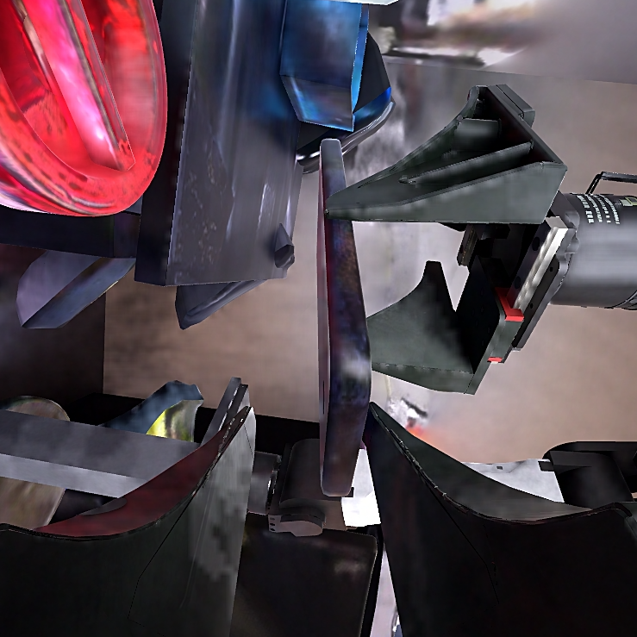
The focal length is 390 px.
Need depth of the dark grey smartphone at (349, 352) from the camera. (in cm) A rough figure will do. Number only. 10
So how far away from us is the blue open box at (310, 40) in this picture, in cm? A rough figure will do. Number only. 58
Seen from the camera, which is farther off, point (41, 124) or point (240, 150)? point (240, 150)
What's the camera's distance to point (39, 424), in cm? A rough figure will do. Number only. 45
